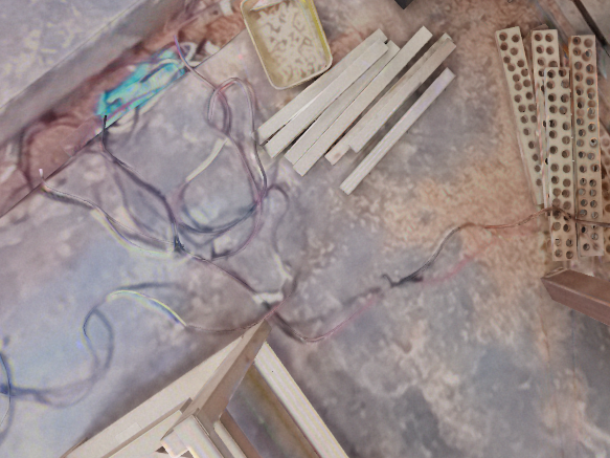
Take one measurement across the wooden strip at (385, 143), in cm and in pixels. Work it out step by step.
Real size ≈ 31.3 cm
Opposite edges: (343, 191), (451, 71)
Apparent size = √((451 - 343)² + (191 - 71)²) = 161 px
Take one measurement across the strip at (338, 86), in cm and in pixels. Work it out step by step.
Real size ≈ 30.0 cm
Opposite edges: (267, 153), (384, 43)
Apparent size = √((384 - 267)² + (153 - 43)²) = 161 px
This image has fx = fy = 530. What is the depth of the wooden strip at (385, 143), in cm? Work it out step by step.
Distance from the camera = focal length × real size / apparent size = 530 × 31.3 / 161 = 103.0 cm
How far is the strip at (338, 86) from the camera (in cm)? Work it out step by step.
Distance from the camera = focal length × real size / apparent size = 530 × 30.0 / 161 = 98.8 cm
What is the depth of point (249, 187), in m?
1.027
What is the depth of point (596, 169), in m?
1.046
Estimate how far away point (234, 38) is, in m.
1.013
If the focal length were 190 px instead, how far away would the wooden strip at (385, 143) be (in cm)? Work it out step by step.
Distance from the camera = focal length × real size / apparent size = 190 × 31.3 / 161 = 36.9 cm
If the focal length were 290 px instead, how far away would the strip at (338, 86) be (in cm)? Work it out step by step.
Distance from the camera = focal length × real size / apparent size = 290 × 30.0 / 161 = 54.0 cm
